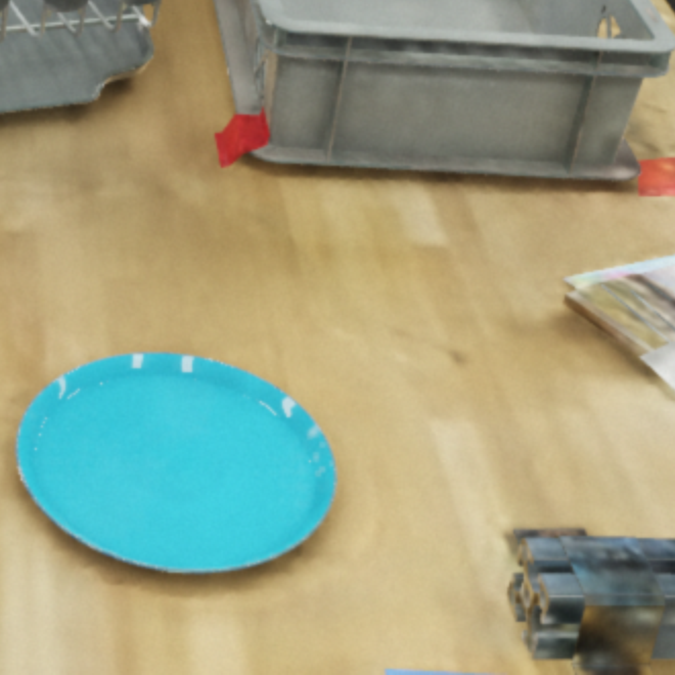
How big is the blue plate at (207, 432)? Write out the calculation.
Real span ≈ 17.8 cm
Edge pixels: (16, 462), (334, 462)
Span in the image = 334 − 16 = 318 px
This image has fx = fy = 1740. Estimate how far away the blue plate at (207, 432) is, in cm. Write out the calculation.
Depth = focal length × real span ÷ span in the image = 1740 × 17.8 ÷ 318 = 97.4 cm
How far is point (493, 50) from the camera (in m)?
1.220
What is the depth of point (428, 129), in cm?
125.5
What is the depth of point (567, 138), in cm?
126.3
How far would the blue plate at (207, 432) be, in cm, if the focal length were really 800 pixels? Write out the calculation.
Depth = focal length × real span ÷ span in the image = 800 × 17.8 ÷ 318 = 44.8 cm
